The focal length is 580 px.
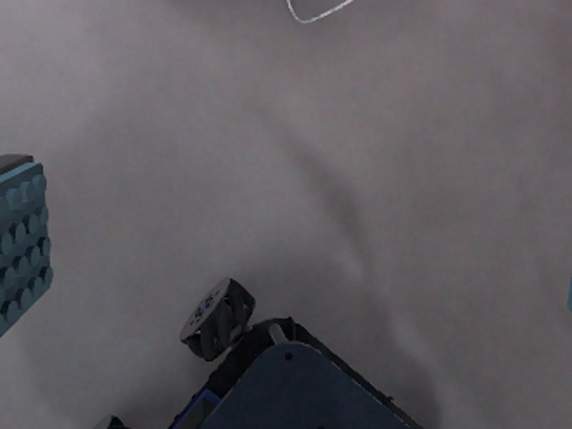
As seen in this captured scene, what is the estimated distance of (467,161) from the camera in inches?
47.39

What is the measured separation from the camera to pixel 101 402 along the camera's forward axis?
1.127 meters

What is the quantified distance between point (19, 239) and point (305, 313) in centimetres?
111.0

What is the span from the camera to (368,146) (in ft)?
3.819

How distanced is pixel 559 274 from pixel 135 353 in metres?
0.885

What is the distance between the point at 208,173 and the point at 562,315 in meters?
0.810

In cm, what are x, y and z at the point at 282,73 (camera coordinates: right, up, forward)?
(-0.7, 27.5, 111.9)

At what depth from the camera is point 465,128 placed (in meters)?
1.196

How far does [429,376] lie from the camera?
123.7 centimetres

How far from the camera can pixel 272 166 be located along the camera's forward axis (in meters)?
1.135

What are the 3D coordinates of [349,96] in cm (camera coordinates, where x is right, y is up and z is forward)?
(12.7, 23.6, 114.7)

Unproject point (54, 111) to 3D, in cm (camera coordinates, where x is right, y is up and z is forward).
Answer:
(-42.4, 18.9, 105.5)

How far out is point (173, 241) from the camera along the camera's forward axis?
1118 mm

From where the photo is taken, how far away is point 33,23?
1.032 m

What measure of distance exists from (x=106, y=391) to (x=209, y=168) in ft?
1.507

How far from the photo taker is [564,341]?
1283 millimetres
